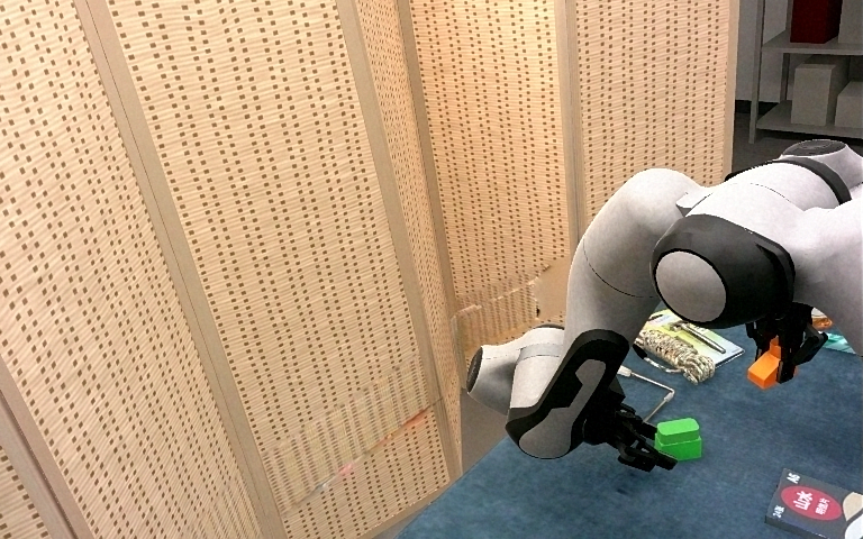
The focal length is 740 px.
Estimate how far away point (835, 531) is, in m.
0.981
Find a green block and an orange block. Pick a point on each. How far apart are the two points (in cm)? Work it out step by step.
Green block: at (678, 436), depth: about 112.8 cm
Orange block: at (763, 367), depth: about 107.8 cm
Difference across the image: about 15.5 cm
Depth difference = 112.8 - 107.8 = 5.0 cm
Straight-line distance = sqrt(difference across the image^2 + depth difference^2) = sqrt(15.5^2 + 5.0^2) = 16.3 cm
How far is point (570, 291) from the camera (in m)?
0.835
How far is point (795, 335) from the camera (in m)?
1.029
